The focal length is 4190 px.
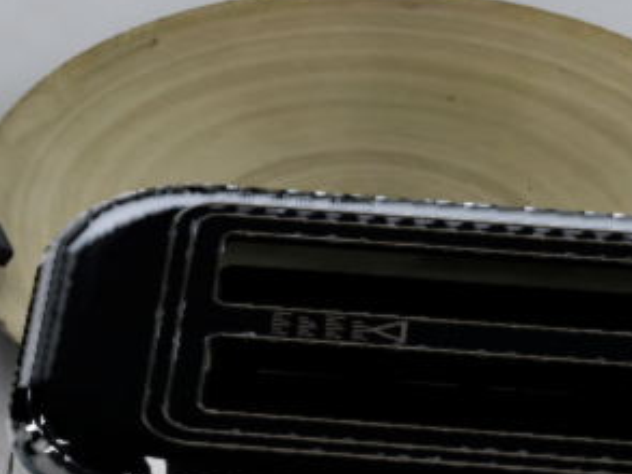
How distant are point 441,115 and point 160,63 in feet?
0.348

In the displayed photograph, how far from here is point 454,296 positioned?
1209 mm

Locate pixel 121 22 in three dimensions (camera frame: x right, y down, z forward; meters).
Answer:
(-0.075, -0.083, 1.619)

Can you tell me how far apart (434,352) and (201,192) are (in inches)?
3.93

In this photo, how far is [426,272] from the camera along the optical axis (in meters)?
1.241

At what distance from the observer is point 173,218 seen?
3.958 ft

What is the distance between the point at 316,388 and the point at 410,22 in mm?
436

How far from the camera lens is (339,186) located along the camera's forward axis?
59.92 inches

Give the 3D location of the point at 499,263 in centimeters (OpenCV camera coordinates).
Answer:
(5.4, 0.8, 123.7)

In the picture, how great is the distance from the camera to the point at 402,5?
1.592m

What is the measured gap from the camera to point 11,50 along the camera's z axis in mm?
1599

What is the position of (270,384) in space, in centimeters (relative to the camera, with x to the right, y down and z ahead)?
(-1.3, 4.1, 117.0)

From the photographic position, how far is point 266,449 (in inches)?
44.09

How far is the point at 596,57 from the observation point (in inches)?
61.84

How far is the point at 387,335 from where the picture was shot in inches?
45.82

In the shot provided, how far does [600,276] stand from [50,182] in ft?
1.032
